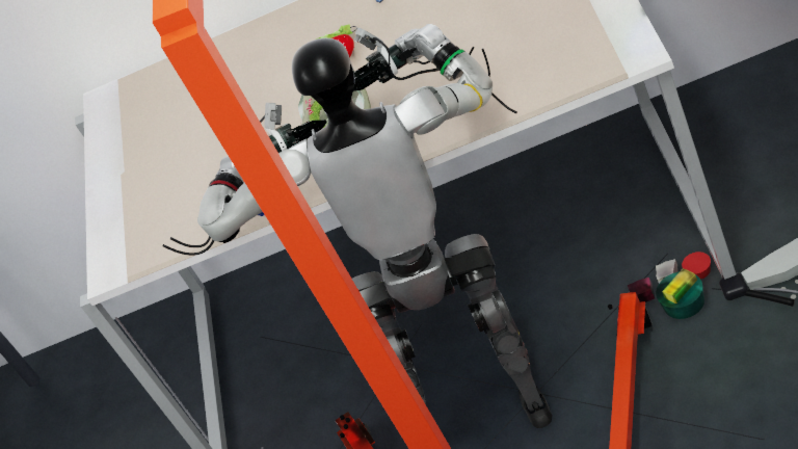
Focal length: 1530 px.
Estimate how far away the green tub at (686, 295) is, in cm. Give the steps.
Actual span ≈ 12.2 cm
Edges: (671, 273), (692, 315)
Span in the image = sqrt((692 - 671)^2 + (315 - 273)^2) = 47 px
Depth = focal length * actual span / span in the image = 1530 * 12.2 / 47 = 397.1 cm
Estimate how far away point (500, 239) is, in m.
4.155
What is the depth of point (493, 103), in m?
3.333
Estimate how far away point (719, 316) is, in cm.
370.5
